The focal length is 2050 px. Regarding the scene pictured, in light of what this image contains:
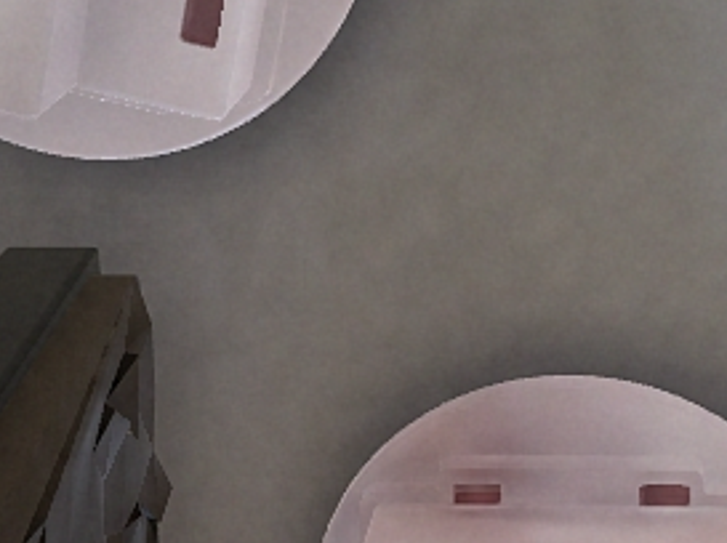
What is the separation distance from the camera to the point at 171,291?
0.12m

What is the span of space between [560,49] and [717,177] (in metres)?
0.01

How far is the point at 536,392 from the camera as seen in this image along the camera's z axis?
109mm

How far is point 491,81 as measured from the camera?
4.27 inches

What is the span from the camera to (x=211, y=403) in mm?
117

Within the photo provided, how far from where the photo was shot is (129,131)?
10.8 cm

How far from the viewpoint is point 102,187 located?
11.4 cm

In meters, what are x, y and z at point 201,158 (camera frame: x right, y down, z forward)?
(-0.009, -0.006, 0.112)

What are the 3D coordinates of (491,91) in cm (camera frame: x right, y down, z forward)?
(0.7, -1.0, 10.9)

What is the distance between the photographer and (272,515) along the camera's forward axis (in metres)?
0.12

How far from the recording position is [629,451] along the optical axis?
10.9cm

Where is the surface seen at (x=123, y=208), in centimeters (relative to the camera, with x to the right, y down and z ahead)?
(-1.3, -0.3, 11.4)

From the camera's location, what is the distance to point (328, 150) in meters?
0.11

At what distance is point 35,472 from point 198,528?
0.160 feet
